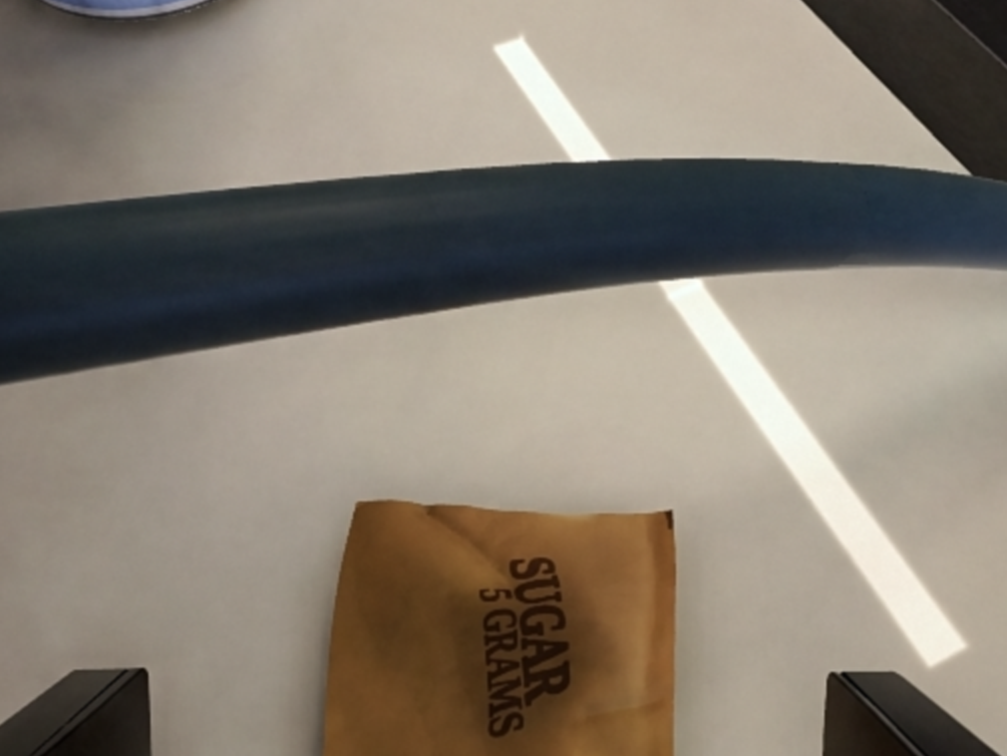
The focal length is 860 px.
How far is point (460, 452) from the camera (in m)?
0.135
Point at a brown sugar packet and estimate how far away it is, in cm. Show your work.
Position in the image: (430, 754)
Endpoints: (325, 731), (673, 737)
Apparent size = √((673 − 325)² + (737 − 731)²) = 348 px
Physical size ≈ 4.5 cm
Distance = focal length × physical size / apparent size = 860 × 4.5 / 348 = 11.1 cm
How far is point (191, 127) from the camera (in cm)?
16.7
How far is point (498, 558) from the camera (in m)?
0.122
